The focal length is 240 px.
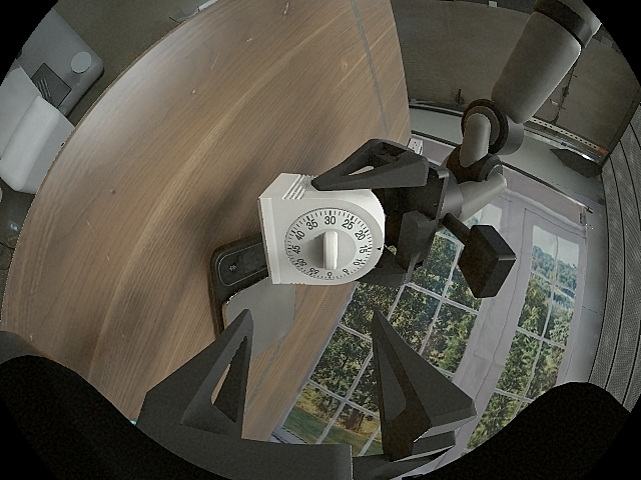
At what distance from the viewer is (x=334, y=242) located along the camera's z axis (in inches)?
6.27

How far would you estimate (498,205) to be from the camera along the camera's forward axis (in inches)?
28.91

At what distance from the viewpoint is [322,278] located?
19.2 centimetres

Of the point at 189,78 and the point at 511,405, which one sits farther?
the point at 511,405

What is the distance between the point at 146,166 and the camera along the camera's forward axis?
0.170 meters

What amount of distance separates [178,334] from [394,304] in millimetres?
597

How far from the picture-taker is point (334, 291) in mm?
632

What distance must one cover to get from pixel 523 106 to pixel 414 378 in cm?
25.9

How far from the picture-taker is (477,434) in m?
0.454

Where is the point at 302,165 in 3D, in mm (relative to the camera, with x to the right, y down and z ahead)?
(-27, -113, 359)

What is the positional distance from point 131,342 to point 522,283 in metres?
0.961

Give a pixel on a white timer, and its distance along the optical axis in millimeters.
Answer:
(304,252), 173 millimeters

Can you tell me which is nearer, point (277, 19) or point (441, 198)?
point (441, 198)

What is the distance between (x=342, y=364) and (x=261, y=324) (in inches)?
16.98

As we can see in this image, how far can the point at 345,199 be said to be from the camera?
154 millimetres

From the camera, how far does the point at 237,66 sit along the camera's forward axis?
20.4cm

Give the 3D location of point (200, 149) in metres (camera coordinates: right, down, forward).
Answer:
(-0.119, -0.090, 0.212)

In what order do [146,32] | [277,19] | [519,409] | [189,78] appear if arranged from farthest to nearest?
[146,32]
[519,409]
[277,19]
[189,78]
